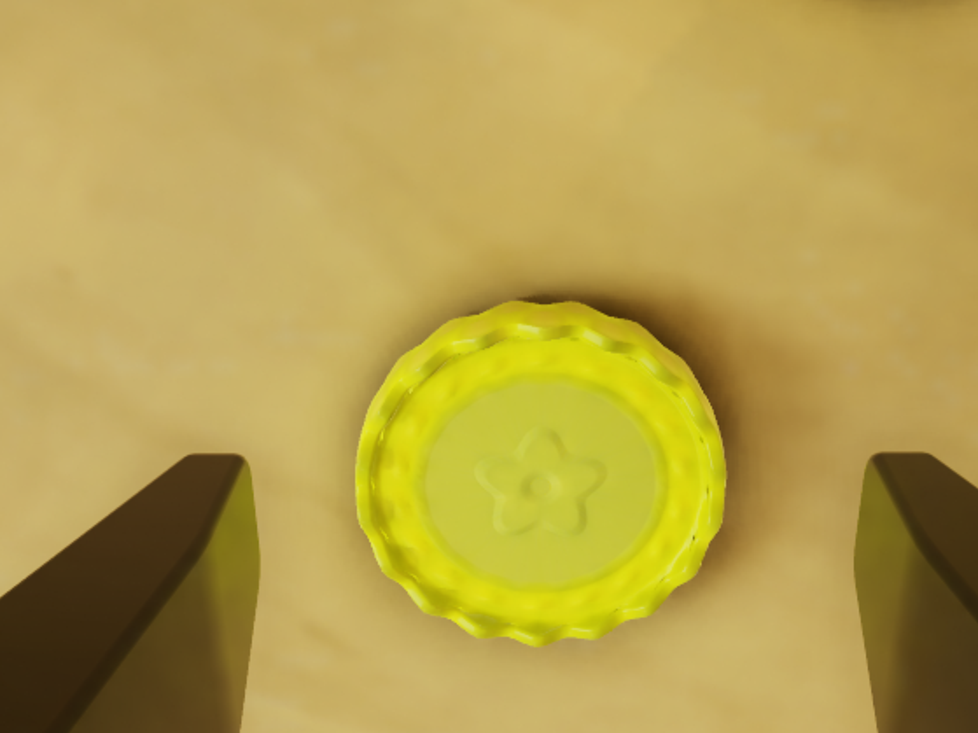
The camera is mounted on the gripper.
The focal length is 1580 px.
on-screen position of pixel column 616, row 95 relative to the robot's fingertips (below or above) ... above
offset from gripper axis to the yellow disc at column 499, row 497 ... 0.5 centimeters left, 1.3 centimeters down
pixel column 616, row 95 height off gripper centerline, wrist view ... 2.0 centimeters up
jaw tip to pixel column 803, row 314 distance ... 3.6 centimeters
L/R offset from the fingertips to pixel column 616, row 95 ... 0.5 centimeters right
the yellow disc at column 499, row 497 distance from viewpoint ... 13.7 centimeters
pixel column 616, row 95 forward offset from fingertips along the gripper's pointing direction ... 2.9 centimeters
